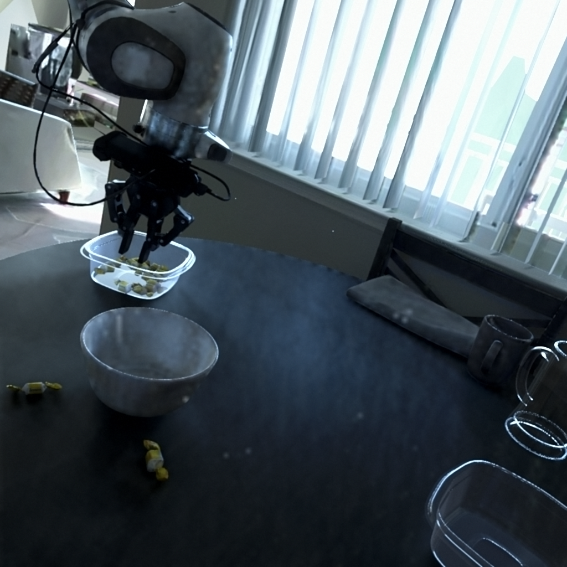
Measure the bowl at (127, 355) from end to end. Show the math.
Real size ≈ 14.8 cm
Edge pixels: (84, 362), (215, 362)
Size in pixels = 215 − 84 = 131 px
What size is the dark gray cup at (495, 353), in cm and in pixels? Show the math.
Real size ≈ 13.2 cm
Edge pixels: (481, 383), (512, 320)
Size in pixels = √((512 − 481)² + (383 − 320)²) = 70 px
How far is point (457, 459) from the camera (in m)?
0.744
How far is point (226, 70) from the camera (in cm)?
70.1
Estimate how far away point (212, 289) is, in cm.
101.7
